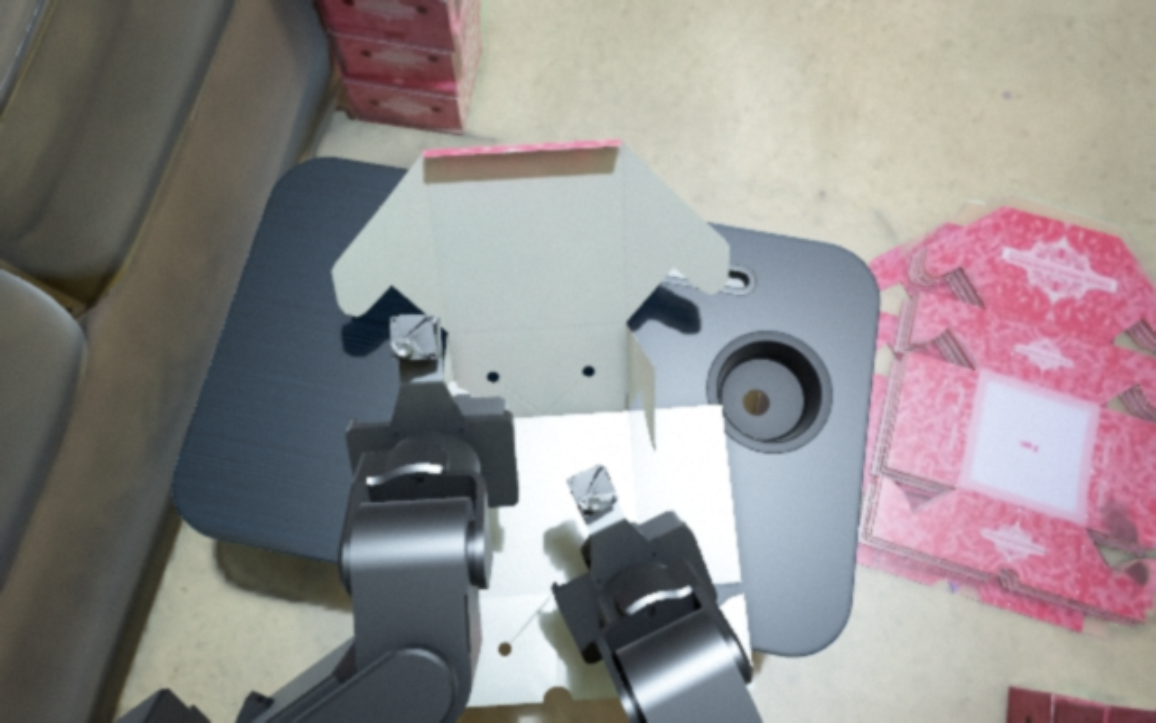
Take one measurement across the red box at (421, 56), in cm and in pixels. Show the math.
Real size ≈ 15.8 cm
Edges: (341, 73), (471, 47)
Size in the image = √((471 - 341)² + (73 - 47)²) = 133 px
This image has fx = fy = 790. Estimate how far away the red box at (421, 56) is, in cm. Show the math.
Distance from the camera = focal length × real size / size in the image = 790 × 15.8 / 133 = 93.8 cm
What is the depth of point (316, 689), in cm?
39.3
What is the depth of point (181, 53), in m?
0.65
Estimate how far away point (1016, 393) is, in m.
0.90
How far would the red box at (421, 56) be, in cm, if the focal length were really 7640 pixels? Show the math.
Distance from the camera = focal length × real size / size in the image = 7640 × 15.8 / 133 = 907.6 cm
